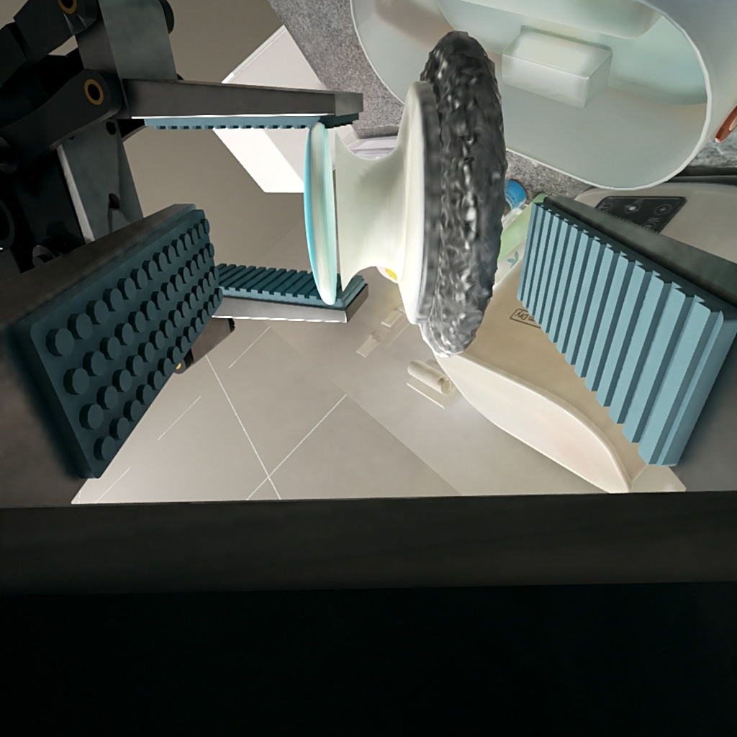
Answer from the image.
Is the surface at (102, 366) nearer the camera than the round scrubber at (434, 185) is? yes
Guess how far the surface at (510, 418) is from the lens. 0.503 metres
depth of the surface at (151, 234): 0.077 metres
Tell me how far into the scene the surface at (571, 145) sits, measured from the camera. 0.240 metres
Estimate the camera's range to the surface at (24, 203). 0.157 metres
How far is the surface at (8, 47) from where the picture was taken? 0.125 metres
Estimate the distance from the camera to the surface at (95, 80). 0.122 metres
